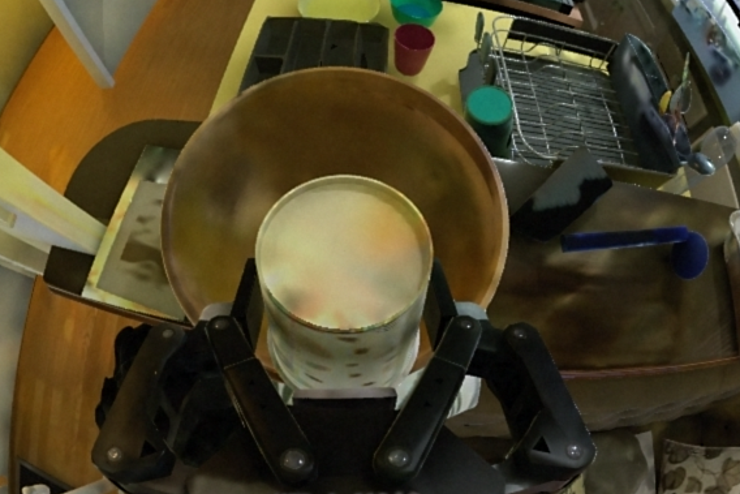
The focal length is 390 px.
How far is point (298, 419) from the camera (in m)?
0.097
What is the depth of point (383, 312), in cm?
11.9
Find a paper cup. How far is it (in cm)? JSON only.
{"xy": [331, 249], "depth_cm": 13.2}
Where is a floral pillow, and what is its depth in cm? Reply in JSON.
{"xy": [685, 460], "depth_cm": 64.1}
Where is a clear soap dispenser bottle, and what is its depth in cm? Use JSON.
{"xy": [718, 140], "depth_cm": 46.0}
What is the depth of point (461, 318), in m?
0.126
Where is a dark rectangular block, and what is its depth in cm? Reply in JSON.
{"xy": [547, 223], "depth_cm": 38.6}
